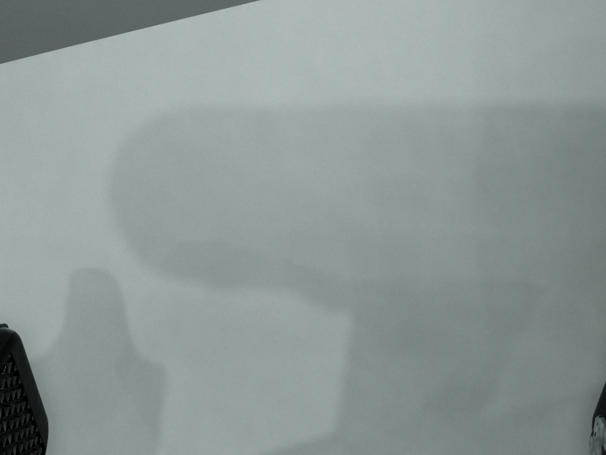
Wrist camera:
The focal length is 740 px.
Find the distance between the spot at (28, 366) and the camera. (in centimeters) I'd say 9.4 cm.
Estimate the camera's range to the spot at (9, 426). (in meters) 0.088 m from the camera.
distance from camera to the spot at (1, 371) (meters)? Close to 0.085 m.
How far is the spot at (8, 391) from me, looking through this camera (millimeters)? About 87 mm from the camera.
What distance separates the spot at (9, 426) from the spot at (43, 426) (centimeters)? I get 1.2 cm.
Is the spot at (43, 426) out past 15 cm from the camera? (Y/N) N
